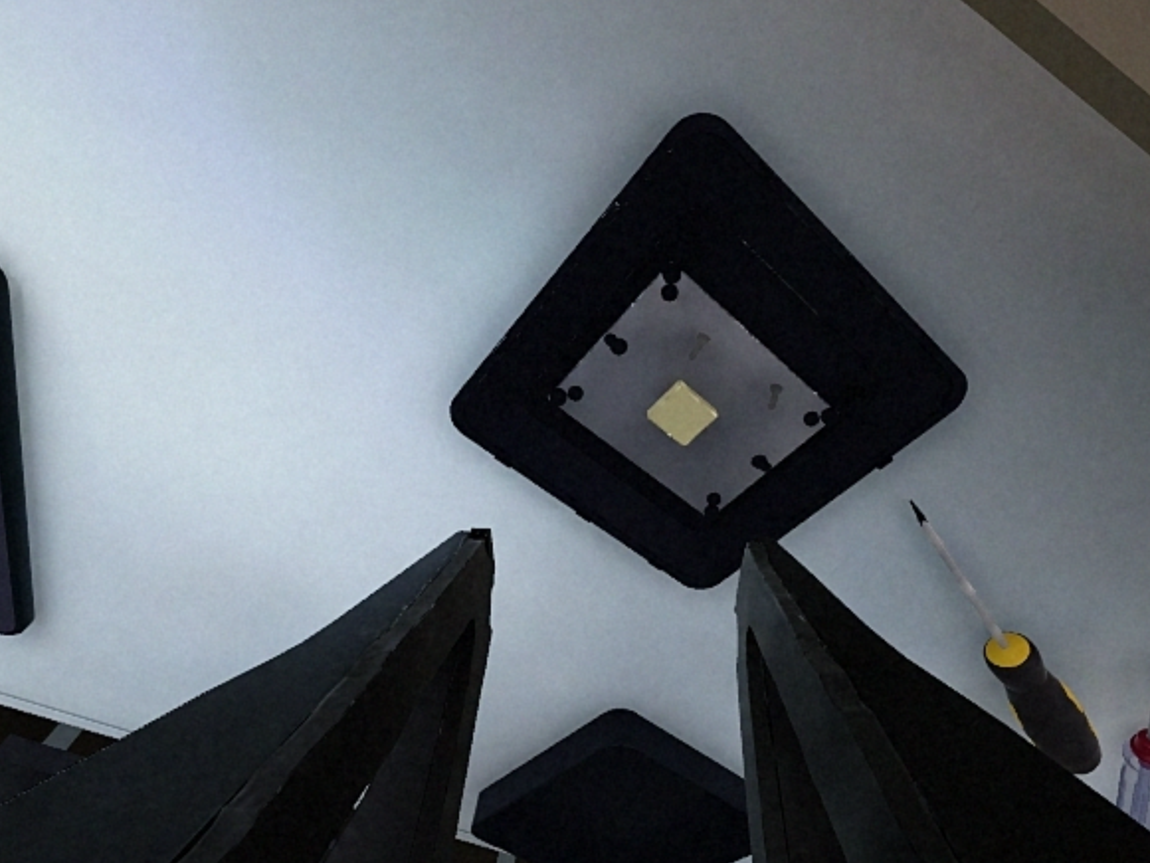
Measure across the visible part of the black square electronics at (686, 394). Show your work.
Real size ~ 10.7 cm
Endpoints: (572, 509), (840, 241)
Size in the image = sqrt((840 - 572)**2 + (509 - 241)**2) = 379 px
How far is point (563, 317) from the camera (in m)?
0.16
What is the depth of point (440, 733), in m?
0.08
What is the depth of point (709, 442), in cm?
18.2
